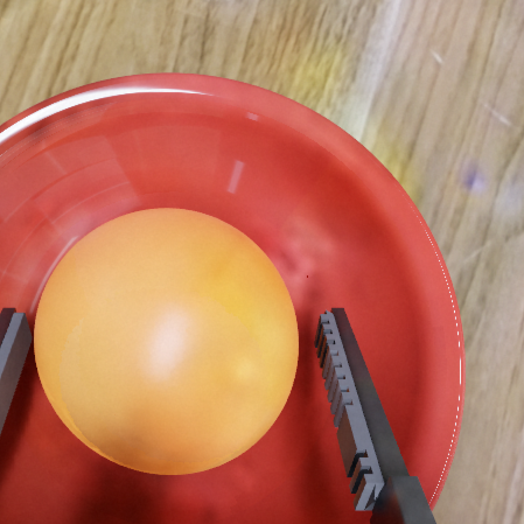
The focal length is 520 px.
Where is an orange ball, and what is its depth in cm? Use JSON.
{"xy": [140, 381], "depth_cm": 11.8}
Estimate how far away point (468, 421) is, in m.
0.192
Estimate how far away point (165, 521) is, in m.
0.168
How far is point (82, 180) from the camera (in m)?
0.177
